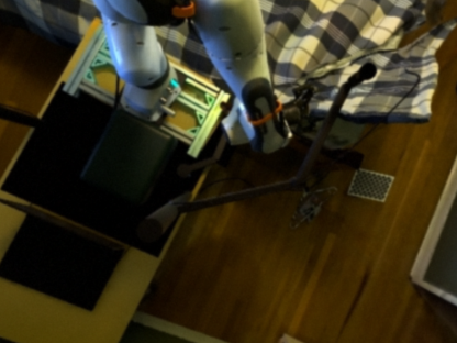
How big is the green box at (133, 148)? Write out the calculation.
Physical size ≈ 26.2 cm
Edge pixels: (110, 193), (148, 122)
Apparent size = √((148 - 110)² + (193 - 122)²) = 81 px
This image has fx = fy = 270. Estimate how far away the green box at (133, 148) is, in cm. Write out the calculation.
Distance = focal length · physical size / apparent size = 270 · 26.2 / 81 = 87.3 cm
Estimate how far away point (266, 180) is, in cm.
184.7
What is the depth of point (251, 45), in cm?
45.0
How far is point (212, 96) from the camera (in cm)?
103.3
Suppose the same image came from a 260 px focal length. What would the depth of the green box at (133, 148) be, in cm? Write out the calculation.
Distance = focal length · physical size / apparent size = 260 · 26.2 / 81 = 84.1 cm
